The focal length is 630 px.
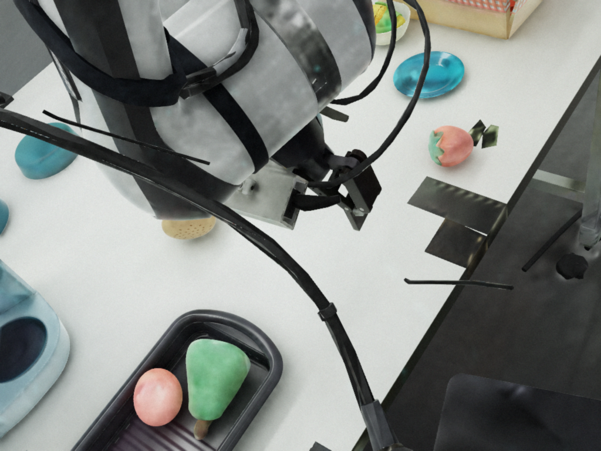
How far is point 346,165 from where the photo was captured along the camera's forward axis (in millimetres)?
521

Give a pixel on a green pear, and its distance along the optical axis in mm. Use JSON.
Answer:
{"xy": [223, 378], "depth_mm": 623}

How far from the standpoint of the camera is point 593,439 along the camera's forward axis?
540 mm

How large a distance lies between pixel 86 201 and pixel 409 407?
0.852 m

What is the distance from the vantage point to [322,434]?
611 mm

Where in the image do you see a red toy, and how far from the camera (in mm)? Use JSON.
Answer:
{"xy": [164, 407], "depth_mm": 633}

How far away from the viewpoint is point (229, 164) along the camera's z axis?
1.089ft

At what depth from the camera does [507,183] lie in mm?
741

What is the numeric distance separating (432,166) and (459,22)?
0.895 ft

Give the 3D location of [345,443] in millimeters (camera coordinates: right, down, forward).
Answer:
(43, 208, 601)

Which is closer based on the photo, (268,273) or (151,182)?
(151,182)

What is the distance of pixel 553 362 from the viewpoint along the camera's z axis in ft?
4.500

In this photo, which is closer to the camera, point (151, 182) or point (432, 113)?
point (151, 182)

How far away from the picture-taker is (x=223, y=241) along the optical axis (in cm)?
80.3

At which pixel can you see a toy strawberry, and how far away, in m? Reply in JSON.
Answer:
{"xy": [446, 152], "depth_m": 0.742}

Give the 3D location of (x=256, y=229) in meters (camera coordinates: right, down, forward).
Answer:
(-0.018, 0.002, 0.252)

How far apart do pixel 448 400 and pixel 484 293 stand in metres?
0.971

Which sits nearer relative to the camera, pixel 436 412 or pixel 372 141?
pixel 372 141

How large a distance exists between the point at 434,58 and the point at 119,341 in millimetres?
579

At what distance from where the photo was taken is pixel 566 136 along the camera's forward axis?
175.3 centimetres
